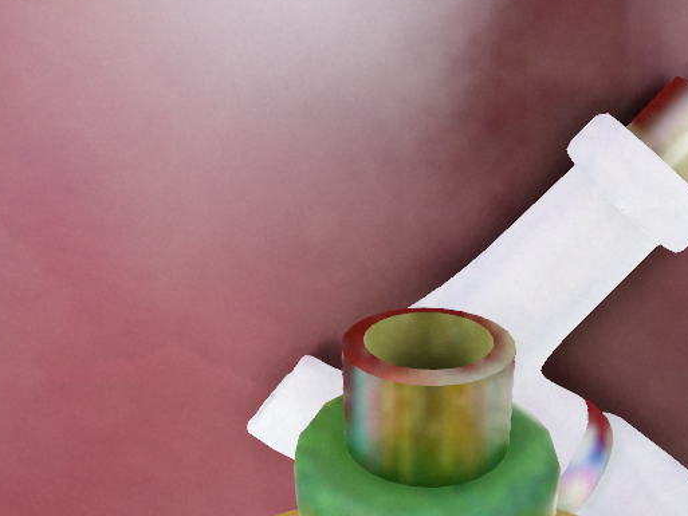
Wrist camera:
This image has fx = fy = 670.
Of the green faucet at pixel <420, 442> and the spot at pixel <317, 103>, the lower depth value goes to the green faucet at pixel <420, 442>.
Of the spot at pixel <413, 114> and the spot at pixel <212, 464>, the lower depth value goes to the spot at pixel <413, 114>.
Of the spot at pixel <73, 243> and the spot at pixel <588, 499>, the lower depth value goes to the spot at pixel <588, 499>.
Of the spot at pixel <298, 197> and the spot at pixel <632, 81>, the lower depth value goes to the spot at pixel <632, 81>.
Straight-line distance, the green faucet at pixel <420, 442> to the spot at pixel <73, 243>: 4.7 inches.
